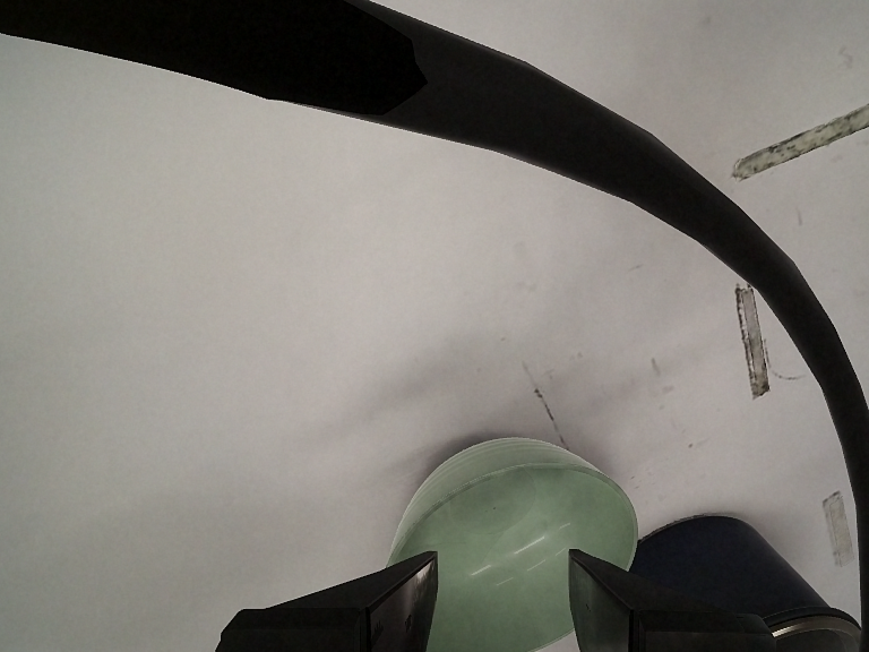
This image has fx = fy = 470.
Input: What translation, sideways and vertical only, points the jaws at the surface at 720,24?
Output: right by 3.9 inches, up by 8.7 inches
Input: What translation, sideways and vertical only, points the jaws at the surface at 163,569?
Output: left by 7.1 inches, down by 1.9 inches
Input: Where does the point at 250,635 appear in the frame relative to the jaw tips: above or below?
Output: below
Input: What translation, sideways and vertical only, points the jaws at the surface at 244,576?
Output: left by 5.7 inches, down by 2.4 inches
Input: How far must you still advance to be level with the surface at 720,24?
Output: about 2.3 inches
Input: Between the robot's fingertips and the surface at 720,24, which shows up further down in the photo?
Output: the robot's fingertips
